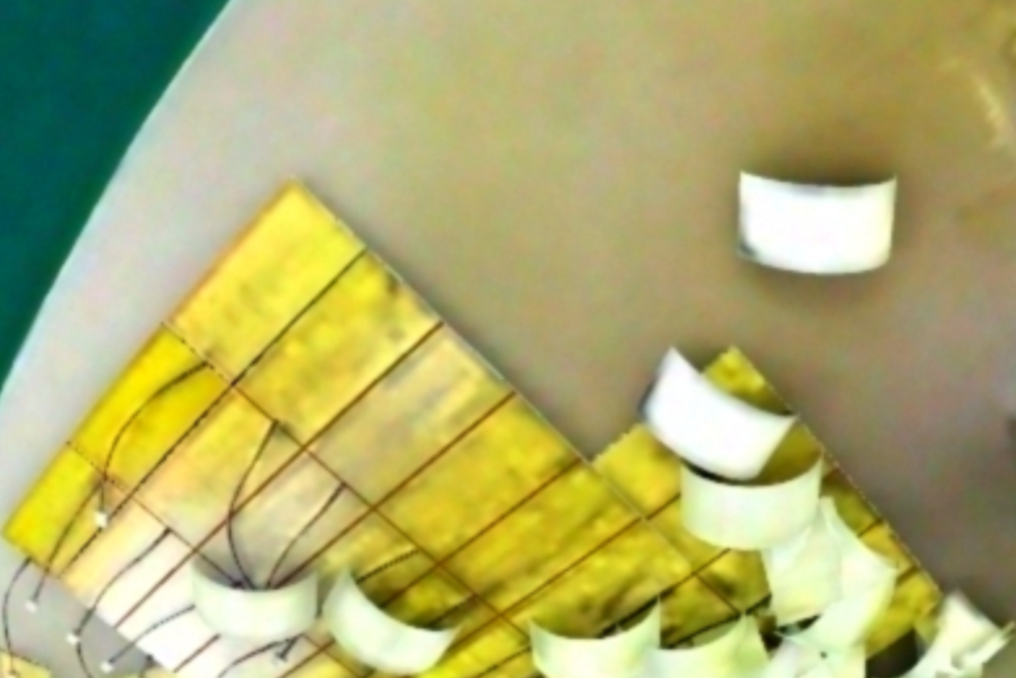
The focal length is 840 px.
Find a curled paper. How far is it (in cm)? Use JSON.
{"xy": [227, 606], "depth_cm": 21.0}
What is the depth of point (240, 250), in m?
0.178
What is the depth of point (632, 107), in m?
0.161
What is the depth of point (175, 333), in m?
0.190
